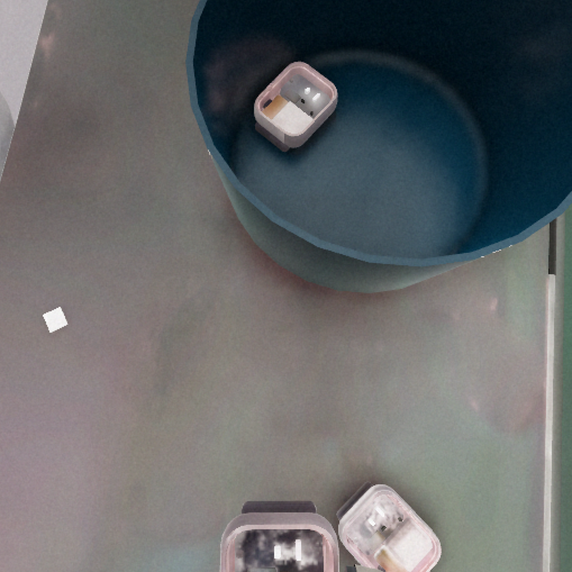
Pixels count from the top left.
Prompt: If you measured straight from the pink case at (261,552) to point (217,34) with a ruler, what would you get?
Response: Roughly 21.6 centimetres.

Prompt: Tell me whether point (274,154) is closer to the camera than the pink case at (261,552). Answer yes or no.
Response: no

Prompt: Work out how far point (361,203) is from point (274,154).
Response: Looks like 6.3 centimetres.

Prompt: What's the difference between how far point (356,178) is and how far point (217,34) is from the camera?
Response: by 4.4 centimetres

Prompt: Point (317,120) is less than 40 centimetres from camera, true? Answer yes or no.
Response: yes

